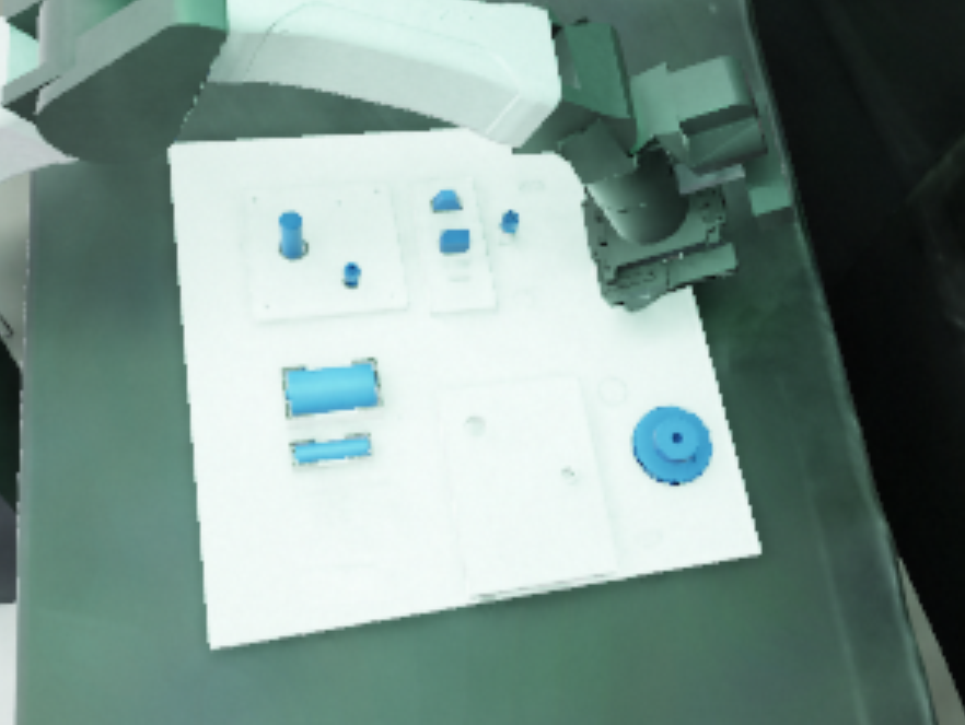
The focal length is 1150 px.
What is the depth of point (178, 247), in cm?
84.5
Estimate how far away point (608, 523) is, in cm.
82.0
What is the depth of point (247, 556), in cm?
76.6
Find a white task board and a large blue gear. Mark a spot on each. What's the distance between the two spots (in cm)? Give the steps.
White task board: pixel (513, 444), depth ≈ 82.7 cm
Large blue gear: pixel (667, 437), depth ≈ 85.0 cm
Gap in the image plane ≈ 11.1 cm
Depth gap = 85.0 - 82.7 = 2.3 cm
Total distance = √(gap in the image plane² + depth gap²) = √(11.1² + 2.3²) = 11.3 cm
